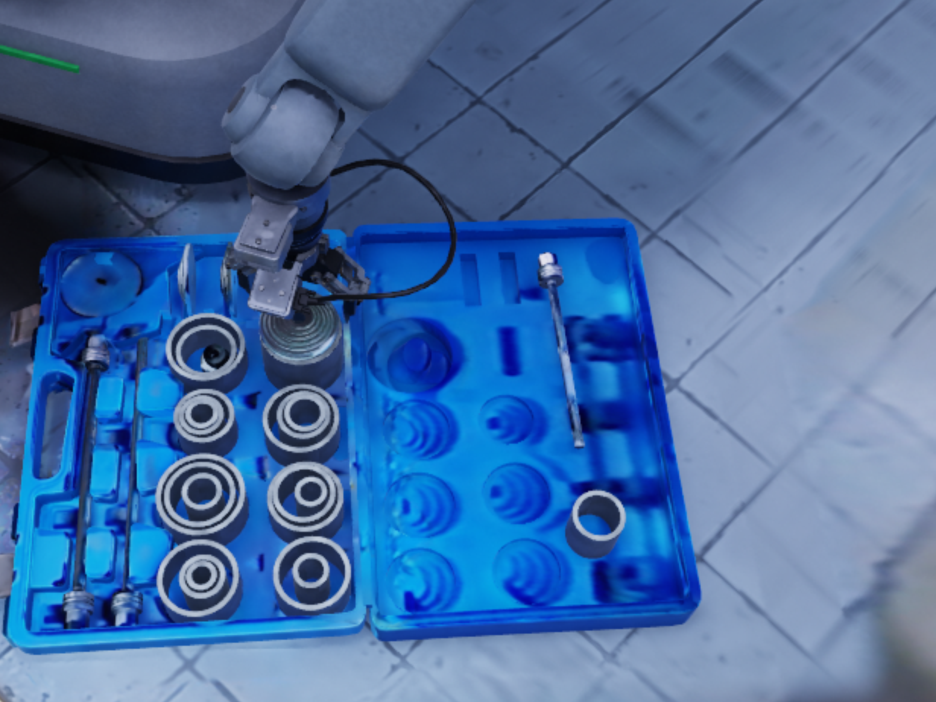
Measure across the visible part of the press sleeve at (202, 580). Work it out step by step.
Actual size ≈ 8.0 cm
Edges: (156, 583), (239, 578)
Apparent size = √((239 − 156)² + (583 − 578)²) = 83 px
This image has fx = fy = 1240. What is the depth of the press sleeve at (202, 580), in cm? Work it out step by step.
Depth = focal length × actual size ÷ apparent size = 1240 × 8.0 ÷ 83 = 119.5 cm
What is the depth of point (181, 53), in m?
1.331
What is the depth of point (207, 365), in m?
1.380
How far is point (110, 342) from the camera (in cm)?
138.4
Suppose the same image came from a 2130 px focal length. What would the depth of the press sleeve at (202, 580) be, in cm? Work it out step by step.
Depth = focal length × actual size ÷ apparent size = 2130 × 8.0 ÷ 83 = 205.3 cm
